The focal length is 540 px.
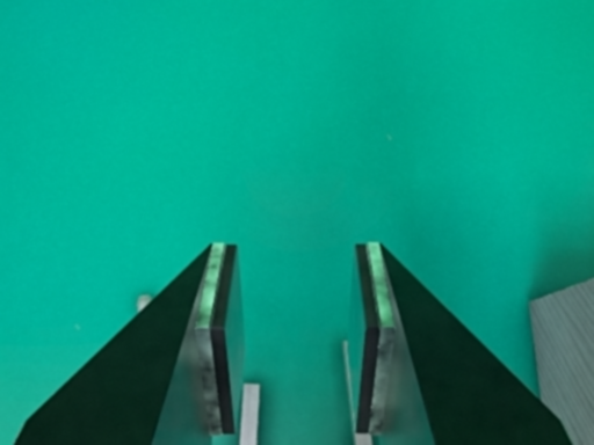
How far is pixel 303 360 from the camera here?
0.28m

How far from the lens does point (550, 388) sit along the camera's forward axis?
0.875 feet

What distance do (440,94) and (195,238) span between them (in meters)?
0.17

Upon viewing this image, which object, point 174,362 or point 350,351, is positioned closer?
point 174,362

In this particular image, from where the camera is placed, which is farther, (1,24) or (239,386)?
(1,24)

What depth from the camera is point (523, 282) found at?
0.30 m

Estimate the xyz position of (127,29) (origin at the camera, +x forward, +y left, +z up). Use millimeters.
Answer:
(342, 109, 123)

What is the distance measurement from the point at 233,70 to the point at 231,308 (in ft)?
0.90

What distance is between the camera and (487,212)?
1.022 feet

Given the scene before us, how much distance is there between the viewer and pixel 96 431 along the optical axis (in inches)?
2.24

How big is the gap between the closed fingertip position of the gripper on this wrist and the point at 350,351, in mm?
12

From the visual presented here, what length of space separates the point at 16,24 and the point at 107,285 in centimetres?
18.4

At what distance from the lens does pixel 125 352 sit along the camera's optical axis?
6.8 cm

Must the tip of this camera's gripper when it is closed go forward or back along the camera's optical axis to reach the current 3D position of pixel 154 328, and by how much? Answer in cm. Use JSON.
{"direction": "back", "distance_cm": 2.6}

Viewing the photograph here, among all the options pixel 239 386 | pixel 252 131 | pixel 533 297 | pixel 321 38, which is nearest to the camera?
pixel 239 386

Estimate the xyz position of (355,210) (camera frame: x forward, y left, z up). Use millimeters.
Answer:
(309, -34, 7)

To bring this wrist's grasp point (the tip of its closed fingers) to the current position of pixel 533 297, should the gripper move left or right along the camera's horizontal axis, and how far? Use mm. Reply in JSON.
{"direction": "right", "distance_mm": 131}

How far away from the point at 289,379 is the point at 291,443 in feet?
0.10

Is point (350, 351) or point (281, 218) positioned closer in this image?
point (350, 351)

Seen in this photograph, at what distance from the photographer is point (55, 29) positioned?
0.34 metres

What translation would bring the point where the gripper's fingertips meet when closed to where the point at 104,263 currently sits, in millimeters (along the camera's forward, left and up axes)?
(197, 106, -5)

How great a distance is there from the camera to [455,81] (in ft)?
1.11

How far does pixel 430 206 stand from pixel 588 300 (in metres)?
0.10

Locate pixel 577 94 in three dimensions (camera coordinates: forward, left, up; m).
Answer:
(0.337, -0.176, 0.081)

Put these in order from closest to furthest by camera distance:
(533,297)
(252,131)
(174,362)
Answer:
(174,362), (533,297), (252,131)

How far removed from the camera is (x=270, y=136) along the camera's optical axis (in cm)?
32.2
